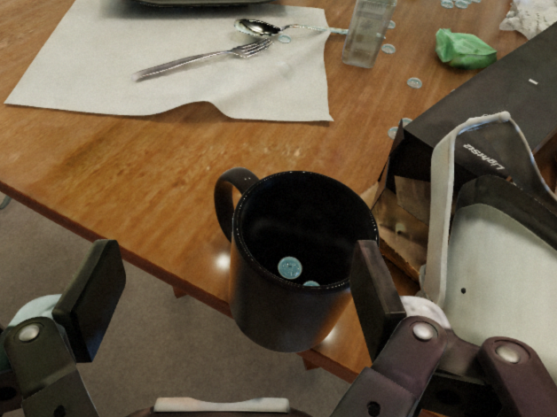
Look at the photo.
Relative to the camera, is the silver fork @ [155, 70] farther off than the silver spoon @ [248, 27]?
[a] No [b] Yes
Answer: a
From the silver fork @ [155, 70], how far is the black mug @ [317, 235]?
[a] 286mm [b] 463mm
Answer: a
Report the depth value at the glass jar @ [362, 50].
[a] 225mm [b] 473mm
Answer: b
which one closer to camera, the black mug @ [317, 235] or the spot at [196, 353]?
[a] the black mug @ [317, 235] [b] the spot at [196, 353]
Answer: a
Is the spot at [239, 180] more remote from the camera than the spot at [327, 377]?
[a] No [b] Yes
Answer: a
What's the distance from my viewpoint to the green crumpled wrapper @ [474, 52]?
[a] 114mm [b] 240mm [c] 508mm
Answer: c
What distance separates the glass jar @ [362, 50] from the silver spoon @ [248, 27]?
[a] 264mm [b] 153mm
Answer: b
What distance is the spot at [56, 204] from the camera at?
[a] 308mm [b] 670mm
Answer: a
